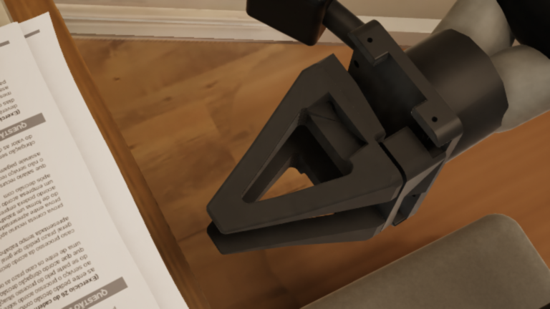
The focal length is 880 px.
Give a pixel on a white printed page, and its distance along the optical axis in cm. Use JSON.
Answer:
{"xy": [94, 153], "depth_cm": 40.1}

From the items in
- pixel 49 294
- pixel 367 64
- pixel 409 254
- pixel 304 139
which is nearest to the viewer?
pixel 49 294

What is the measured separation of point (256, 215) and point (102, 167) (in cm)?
7.7

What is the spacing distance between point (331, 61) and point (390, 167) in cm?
5.7

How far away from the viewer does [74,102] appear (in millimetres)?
411

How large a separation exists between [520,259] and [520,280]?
0.102 feet

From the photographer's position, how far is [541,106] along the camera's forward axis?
1.356 ft

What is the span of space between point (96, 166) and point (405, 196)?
0.145 metres

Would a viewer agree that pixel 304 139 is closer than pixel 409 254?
Yes

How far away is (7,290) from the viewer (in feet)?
1.230

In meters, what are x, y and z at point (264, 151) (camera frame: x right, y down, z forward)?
(-0.005, -0.001, 0.382)

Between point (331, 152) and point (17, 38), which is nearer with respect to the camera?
point (331, 152)

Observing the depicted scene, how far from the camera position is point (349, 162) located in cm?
37.4

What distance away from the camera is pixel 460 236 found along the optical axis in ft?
4.036

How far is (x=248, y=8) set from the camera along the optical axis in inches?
17.95

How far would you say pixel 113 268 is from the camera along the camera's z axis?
37.7cm

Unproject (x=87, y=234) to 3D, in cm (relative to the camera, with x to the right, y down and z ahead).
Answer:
(-8.2, 3.5, 38.3)

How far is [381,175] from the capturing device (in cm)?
36.8
